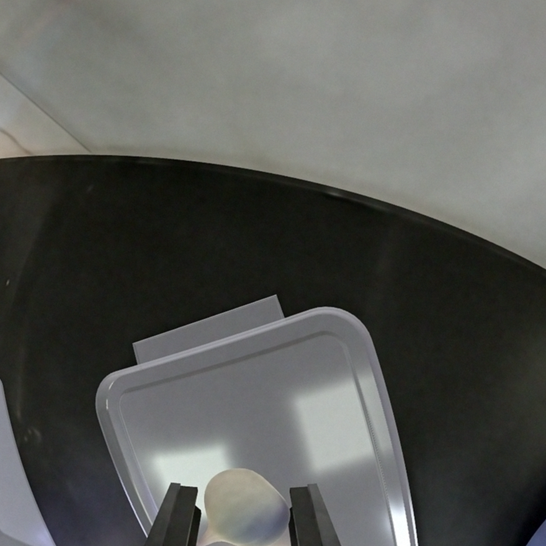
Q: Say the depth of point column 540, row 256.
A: around 118 mm
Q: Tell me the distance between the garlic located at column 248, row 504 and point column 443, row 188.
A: around 151 mm
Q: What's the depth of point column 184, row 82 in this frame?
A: around 93 mm
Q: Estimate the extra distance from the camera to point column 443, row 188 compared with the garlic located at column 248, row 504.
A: around 30 mm
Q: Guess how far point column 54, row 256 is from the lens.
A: around 157 mm
